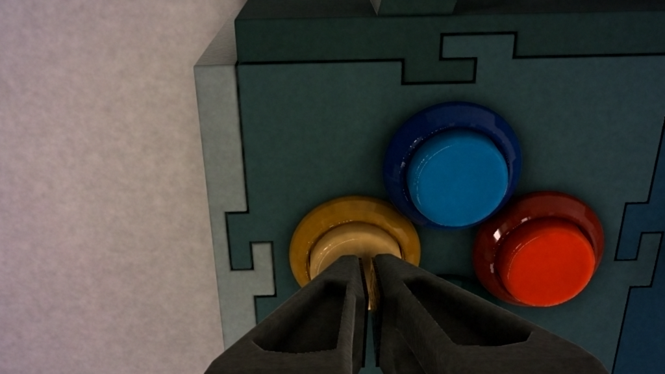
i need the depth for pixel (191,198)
24.7 centimeters
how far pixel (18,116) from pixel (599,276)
20.0 centimeters
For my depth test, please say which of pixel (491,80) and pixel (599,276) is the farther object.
pixel (599,276)
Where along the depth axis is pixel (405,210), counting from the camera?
15.6 centimeters
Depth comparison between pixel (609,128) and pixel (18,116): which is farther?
pixel (18,116)
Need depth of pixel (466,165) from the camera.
14.5 centimeters
